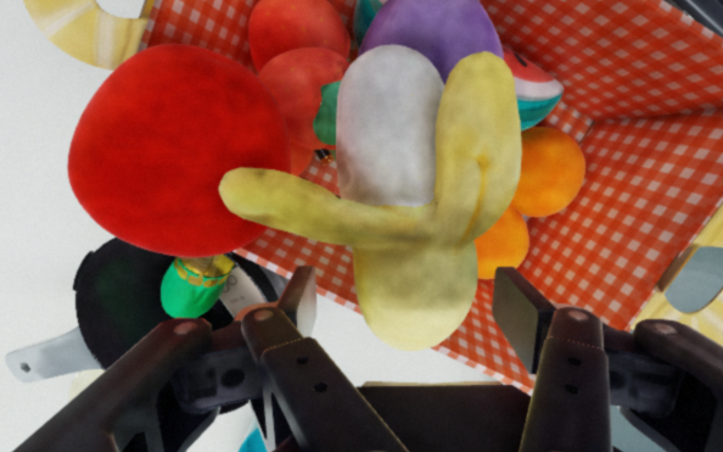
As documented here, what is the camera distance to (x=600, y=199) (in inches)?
8.53

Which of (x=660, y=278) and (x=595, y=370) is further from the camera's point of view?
(x=660, y=278)

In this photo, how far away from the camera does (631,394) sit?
9.1 cm

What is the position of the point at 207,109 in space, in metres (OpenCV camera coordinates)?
(-0.050, -0.038, 0.120)

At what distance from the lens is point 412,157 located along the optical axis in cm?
10.9

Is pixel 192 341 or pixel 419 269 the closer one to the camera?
pixel 192 341

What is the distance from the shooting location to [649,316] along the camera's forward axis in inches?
7.01

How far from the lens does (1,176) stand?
0.900 ft

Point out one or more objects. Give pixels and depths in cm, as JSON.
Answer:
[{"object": "plush banana", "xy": [404, 239], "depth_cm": 10.7}, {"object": "red plush toy", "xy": [134, 185], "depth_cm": 11.7}]

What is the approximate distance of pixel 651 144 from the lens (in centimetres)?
20.1

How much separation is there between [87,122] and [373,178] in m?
0.10

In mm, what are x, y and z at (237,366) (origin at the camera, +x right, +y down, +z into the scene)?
(-31, 35, 93)

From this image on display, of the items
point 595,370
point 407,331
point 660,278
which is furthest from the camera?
point 660,278

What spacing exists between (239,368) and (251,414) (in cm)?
27.0

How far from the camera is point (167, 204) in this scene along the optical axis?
0.12 meters

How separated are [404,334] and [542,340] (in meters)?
0.05

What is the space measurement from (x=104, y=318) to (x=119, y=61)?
0.493 ft

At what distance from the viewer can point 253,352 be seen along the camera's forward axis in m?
0.08
